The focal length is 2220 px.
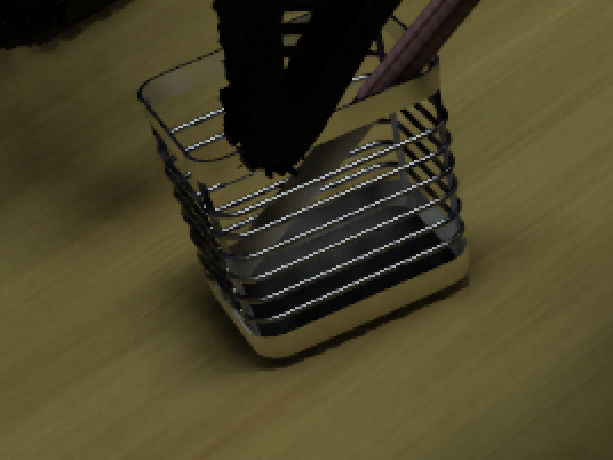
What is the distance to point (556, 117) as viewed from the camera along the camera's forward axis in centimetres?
99.3

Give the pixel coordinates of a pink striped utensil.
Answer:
(426, 37)

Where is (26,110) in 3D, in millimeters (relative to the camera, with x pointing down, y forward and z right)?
(-60, 1112, -141)

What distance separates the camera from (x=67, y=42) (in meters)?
1.163

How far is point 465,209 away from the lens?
95.0 centimetres

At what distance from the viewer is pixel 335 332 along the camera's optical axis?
887mm

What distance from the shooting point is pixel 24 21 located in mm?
521

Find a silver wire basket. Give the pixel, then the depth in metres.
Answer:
(403, 248), 0.929 metres

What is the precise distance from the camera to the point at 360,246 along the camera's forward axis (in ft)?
3.076

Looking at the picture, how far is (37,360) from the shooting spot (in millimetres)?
929

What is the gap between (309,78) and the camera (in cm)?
45.0

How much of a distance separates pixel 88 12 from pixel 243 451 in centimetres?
38.9

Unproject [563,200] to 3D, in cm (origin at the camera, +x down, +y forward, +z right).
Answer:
(-1.2, 93.9, 10.8)
